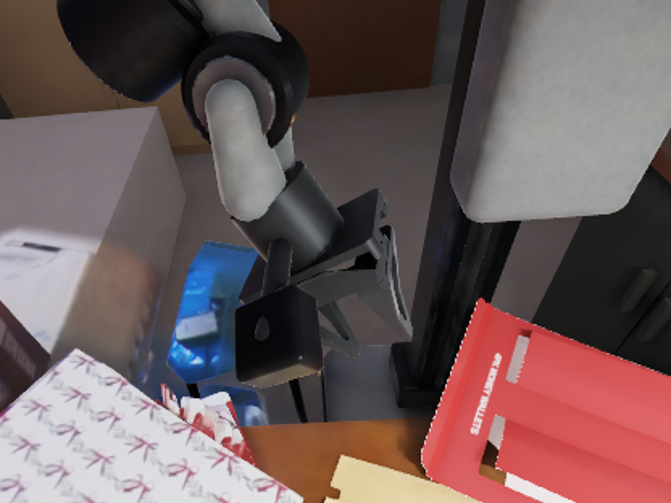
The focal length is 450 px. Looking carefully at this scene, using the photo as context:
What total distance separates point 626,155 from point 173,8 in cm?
41.9

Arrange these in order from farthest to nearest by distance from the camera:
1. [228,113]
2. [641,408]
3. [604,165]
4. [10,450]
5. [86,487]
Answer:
[604,165]
[641,408]
[10,450]
[86,487]
[228,113]

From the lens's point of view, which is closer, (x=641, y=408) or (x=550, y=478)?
(x=550, y=478)

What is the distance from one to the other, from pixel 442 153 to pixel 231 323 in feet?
1.565

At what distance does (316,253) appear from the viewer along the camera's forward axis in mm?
269

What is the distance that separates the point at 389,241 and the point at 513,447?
215mm

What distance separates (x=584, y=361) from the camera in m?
0.427

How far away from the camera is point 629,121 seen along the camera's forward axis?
16.74 inches

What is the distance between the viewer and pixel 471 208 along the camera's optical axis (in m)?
0.485

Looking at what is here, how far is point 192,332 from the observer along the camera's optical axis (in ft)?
2.737

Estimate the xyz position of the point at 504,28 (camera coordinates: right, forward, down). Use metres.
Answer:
(0.130, 0.386, -0.174)

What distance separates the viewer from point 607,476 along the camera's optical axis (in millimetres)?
357

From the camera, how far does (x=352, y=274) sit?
267mm

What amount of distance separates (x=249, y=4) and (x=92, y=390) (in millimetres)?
327

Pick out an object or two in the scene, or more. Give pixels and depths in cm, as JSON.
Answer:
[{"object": "red cardboard package", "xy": [623, 453], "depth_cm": 37.8}]

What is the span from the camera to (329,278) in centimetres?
27.1

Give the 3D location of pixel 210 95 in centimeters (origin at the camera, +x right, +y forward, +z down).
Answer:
(-5.9, 20.9, -7.1)

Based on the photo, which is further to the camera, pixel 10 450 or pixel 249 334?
pixel 10 450
